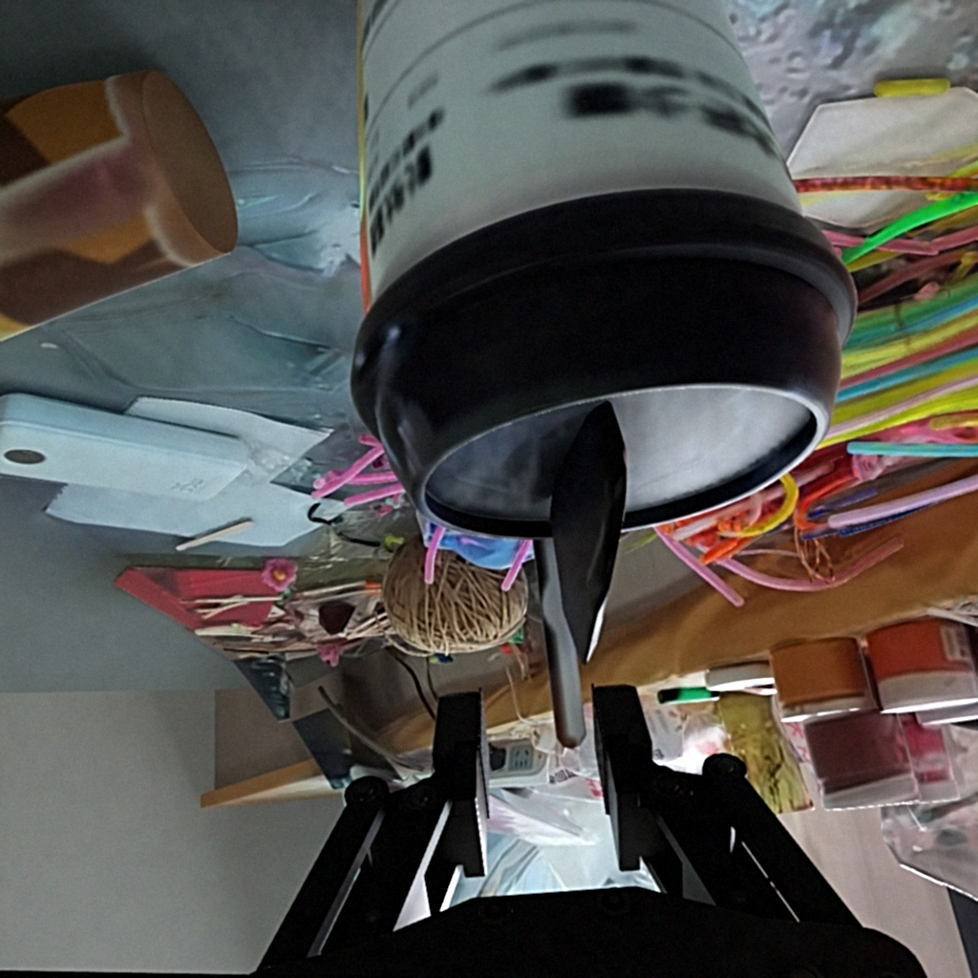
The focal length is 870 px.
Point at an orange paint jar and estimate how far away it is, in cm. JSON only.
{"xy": [898, 655], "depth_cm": 57.9}
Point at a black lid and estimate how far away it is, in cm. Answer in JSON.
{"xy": [565, 376], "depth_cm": 11.7}
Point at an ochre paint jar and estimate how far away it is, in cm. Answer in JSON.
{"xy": [809, 668], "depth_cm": 61.0}
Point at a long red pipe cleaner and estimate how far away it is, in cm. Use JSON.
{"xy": [947, 184], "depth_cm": 33.9}
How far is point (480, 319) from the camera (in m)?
0.122
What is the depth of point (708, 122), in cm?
13.0
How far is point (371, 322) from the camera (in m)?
0.135
